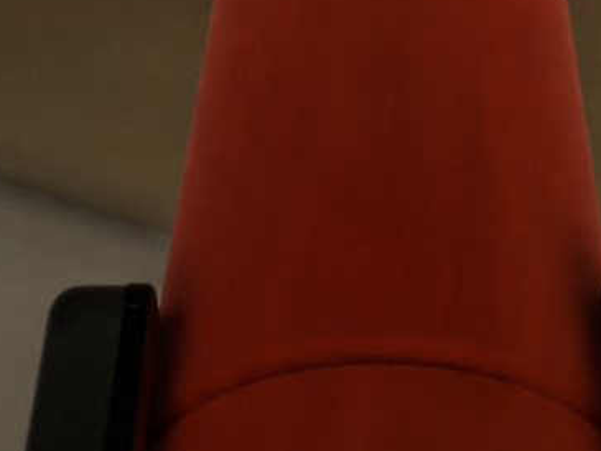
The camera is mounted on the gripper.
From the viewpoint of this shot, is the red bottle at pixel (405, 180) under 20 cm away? yep
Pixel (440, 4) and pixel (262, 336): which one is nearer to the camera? pixel (262, 336)
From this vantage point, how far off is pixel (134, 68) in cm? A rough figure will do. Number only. 21
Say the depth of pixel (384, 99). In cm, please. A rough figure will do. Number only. 11
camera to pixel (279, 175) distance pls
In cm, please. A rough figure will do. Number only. 10
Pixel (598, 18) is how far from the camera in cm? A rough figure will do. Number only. 20
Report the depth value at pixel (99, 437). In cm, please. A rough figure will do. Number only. 9
